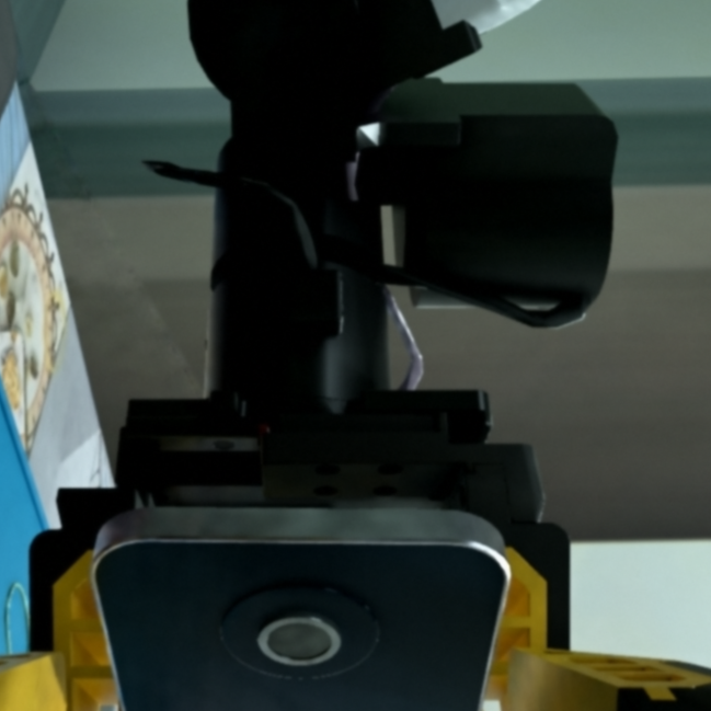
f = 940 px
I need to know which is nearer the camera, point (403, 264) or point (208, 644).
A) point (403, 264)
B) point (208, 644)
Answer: B
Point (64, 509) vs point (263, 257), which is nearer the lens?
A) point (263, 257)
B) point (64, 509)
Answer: B
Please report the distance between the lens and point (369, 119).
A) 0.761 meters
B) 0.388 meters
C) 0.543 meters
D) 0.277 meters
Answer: D
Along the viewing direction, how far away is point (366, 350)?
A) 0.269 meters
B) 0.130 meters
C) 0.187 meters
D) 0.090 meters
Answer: A
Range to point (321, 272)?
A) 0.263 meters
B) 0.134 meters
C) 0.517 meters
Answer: A
